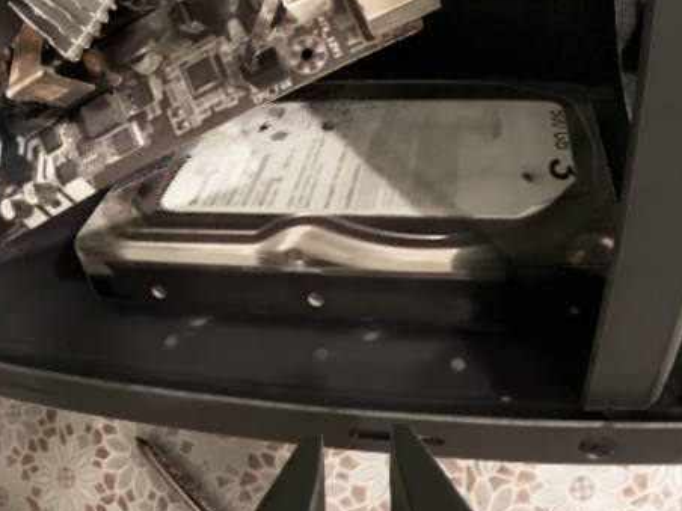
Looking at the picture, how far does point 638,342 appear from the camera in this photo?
0.400ft

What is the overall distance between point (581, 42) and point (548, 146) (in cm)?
9.5

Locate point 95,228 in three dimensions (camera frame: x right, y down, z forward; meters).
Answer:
(-0.067, -0.007, 0.174)

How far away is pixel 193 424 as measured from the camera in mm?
150

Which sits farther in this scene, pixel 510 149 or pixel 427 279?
pixel 510 149

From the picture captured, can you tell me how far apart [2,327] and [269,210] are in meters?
0.087

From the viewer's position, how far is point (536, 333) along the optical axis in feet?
0.516

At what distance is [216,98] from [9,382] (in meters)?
0.094

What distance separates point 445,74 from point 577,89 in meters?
0.074

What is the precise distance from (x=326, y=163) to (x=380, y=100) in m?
0.039

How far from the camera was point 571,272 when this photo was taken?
0.146 meters

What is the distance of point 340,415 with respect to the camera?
13.6 cm

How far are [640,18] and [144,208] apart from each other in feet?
0.549

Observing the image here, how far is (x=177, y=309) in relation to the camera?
0.582 ft

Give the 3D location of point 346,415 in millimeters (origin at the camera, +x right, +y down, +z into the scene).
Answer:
(1, 33, 136)

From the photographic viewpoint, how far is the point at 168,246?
0.165 m

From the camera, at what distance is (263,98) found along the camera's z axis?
0.577 feet

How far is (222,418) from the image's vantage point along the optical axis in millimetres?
146

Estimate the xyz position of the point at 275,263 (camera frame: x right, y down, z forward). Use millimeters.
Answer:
(-16, 2, 160)
